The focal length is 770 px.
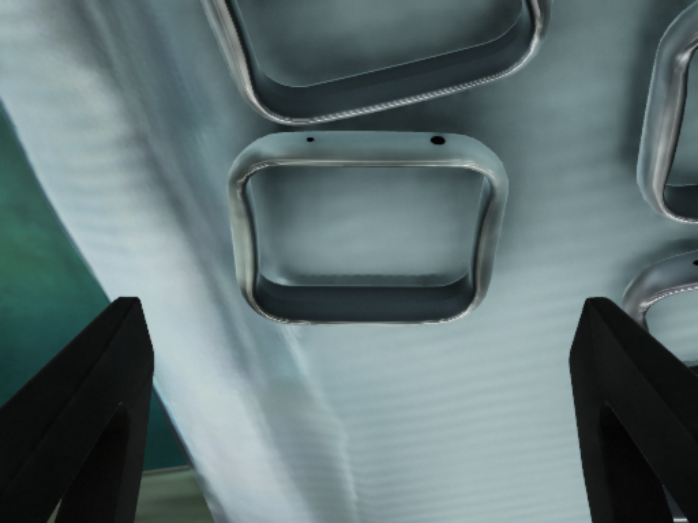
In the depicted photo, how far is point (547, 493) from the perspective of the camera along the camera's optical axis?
202mm

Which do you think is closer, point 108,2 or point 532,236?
point 108,2

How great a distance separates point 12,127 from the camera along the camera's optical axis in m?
0.14

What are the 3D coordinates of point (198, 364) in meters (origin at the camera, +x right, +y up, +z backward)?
(-0.035, -0.024, -0.177)

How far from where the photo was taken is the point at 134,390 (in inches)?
4.20

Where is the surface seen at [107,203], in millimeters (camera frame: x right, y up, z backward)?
(-46, 11, -146)

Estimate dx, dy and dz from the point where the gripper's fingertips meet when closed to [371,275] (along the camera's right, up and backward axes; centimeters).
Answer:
(0.2, 0.7, -3.4)

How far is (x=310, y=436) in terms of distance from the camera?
191 millimetres

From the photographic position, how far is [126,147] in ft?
0.45

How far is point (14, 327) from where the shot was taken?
210 mm

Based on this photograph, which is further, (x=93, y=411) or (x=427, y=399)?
(x=427, y=399)

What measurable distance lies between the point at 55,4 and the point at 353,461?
12.4 cm

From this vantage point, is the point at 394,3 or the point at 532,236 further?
the point at 532,236

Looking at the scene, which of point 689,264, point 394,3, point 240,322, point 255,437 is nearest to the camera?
point 394,3

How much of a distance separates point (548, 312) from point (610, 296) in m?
0.01

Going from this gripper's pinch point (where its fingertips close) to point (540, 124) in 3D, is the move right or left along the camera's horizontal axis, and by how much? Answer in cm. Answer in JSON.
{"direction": "right", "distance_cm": 2.9}

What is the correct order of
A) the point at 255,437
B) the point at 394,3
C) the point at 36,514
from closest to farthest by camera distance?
the point at 36,514
the point at 394,3
the point at 255,437

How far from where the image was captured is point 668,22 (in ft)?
0.37

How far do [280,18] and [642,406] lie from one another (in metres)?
0.07

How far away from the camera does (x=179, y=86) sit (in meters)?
0.12

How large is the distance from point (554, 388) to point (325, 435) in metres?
0.06

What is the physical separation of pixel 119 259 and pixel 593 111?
9.6 centimetres

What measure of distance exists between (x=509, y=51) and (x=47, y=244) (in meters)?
0.13

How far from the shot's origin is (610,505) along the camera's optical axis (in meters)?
0.10

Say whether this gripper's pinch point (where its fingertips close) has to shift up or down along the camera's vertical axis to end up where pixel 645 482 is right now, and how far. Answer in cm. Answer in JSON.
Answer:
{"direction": "down", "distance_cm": 2.0}

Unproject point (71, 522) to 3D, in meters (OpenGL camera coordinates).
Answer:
(-0.035, -0.033, -0.099)

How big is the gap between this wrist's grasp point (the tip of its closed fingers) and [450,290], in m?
0.04
